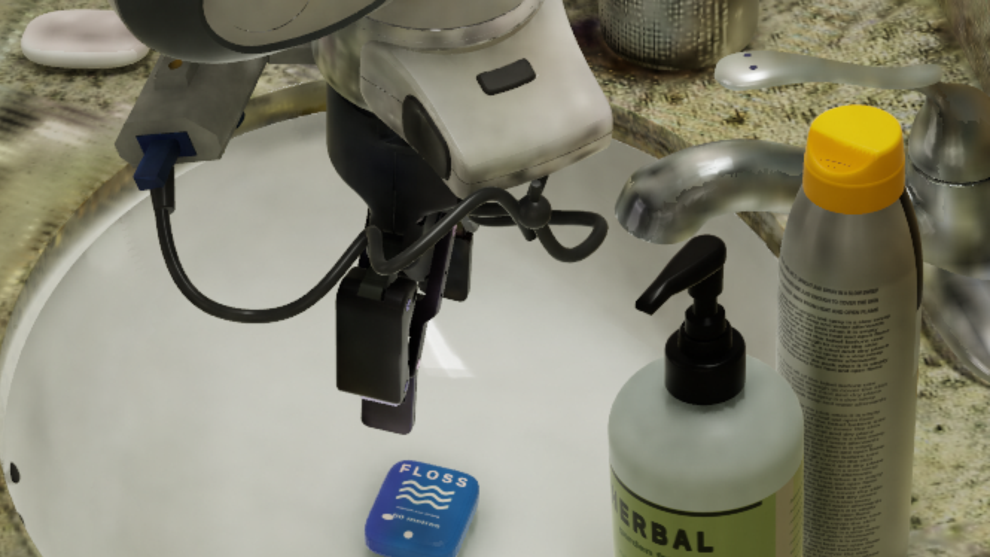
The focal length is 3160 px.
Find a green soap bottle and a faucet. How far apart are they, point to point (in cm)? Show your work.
Green soap bottle: at (687, 486), depth ≈ 108.7 cm
Faucet: at (745, 169), depth ≈ 127.1 cm
Offset in the image plane ≈ 14.2 cm
Depth offset = 127.1 − 108.7 = 18.4 cm
Distance = √(offset in the image plane² + depth offset²) = √(14.2² + 18.4²) = 23.2 cm
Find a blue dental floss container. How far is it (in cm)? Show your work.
Pixel: (442, 502)
Edge pixels: (375, 498), (468, 529)
Apparent size = √((468 − 375)² + (529 − 498)²) = 98 px
Physical size ≈ 4.5 cm
Depth = focal length × physical size / apparent size = 3160 × 4.5 / 98 = 145.1 cm
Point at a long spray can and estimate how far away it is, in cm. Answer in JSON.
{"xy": [850, 523], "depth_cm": 117.4}
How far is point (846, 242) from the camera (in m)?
1.093
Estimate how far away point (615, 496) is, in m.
1.122
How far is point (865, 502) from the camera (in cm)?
116.8
